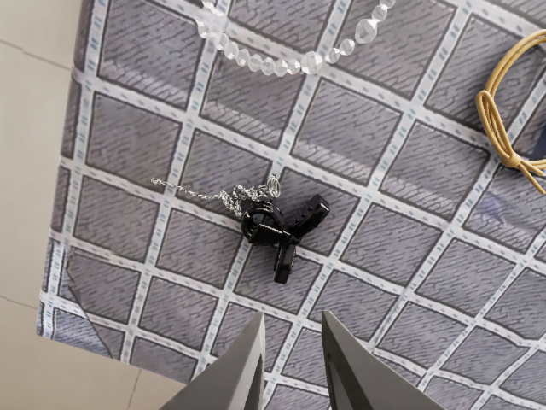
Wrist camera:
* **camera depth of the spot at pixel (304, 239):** 131 millimetres
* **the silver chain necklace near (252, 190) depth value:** 121 millimetres
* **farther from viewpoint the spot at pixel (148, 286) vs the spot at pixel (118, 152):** the spot at pixel (148, 286)
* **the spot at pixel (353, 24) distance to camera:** 103 millimetres
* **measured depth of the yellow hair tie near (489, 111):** 106 millimetres
